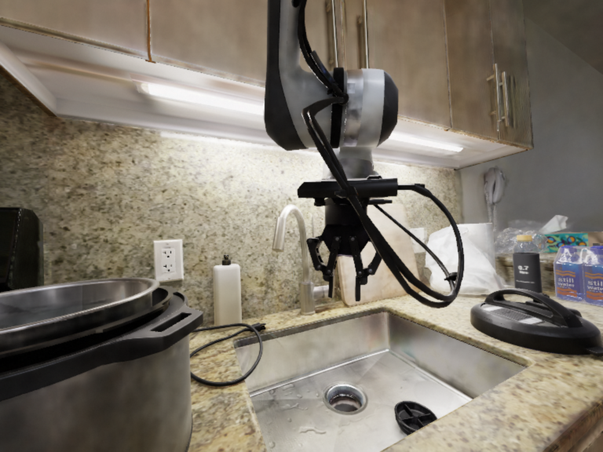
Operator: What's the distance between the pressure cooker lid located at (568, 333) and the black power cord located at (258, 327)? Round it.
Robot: Just about 27 inches.
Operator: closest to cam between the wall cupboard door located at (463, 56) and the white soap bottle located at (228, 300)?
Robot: The white soap bottle.
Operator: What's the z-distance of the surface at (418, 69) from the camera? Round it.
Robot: 26 inches from the camera.
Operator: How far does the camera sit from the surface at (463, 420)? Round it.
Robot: About 12 inches.
